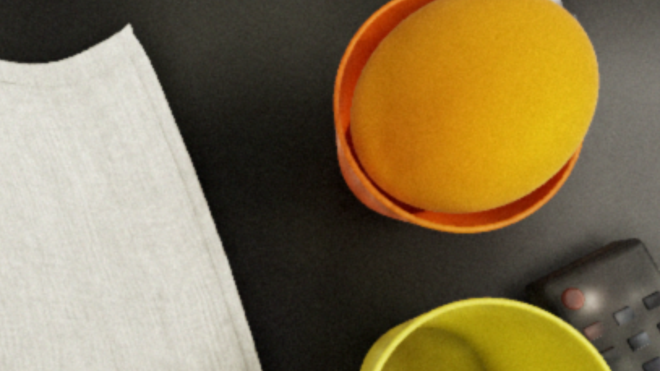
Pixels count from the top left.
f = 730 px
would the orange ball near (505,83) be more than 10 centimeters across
no
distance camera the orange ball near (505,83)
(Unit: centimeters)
18.5 centimeters
